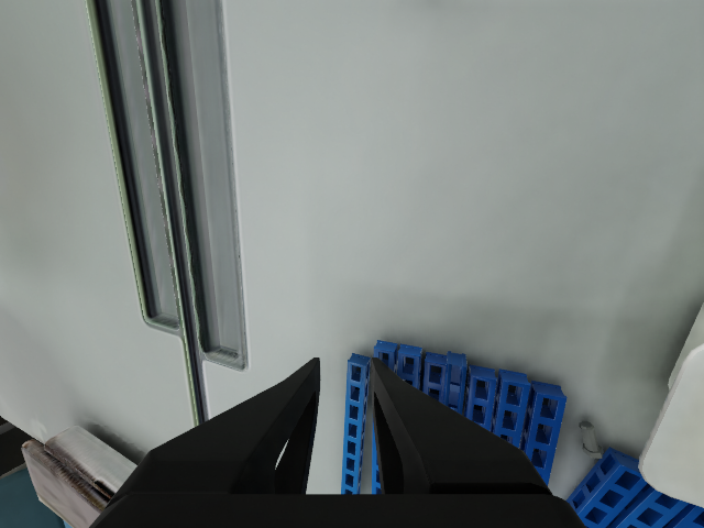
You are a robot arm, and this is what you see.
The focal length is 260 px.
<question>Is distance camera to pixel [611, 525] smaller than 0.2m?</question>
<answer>yes</answer>
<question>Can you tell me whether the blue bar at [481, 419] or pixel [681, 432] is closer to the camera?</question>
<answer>pixel [681, 432]</answer>
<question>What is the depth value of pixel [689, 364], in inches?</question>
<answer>about 2.6in</answer>
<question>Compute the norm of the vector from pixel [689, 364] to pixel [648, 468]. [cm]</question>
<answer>about 3.4cm</answer>
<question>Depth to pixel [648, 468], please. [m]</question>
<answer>about 0.075m</answer>
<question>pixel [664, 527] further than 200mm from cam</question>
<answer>no</answer>
